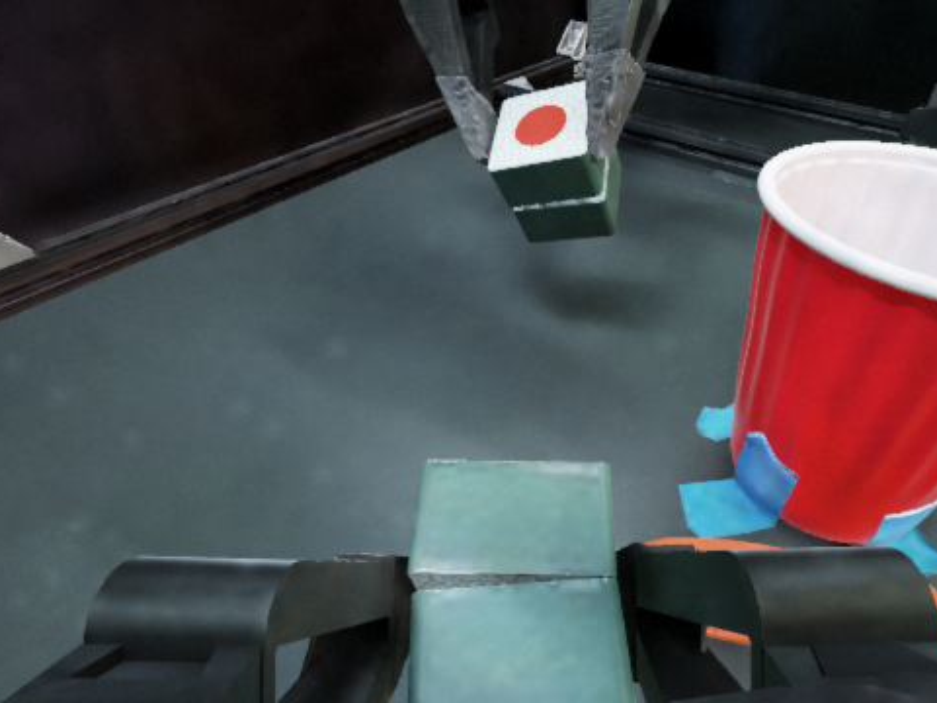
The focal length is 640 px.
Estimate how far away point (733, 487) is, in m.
0.240
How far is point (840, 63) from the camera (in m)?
0.616
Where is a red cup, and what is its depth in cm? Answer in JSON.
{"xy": [848, 291], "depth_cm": 16.2}
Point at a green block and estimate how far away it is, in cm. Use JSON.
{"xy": [533, 508], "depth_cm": 12.0}
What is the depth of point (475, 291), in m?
0.337
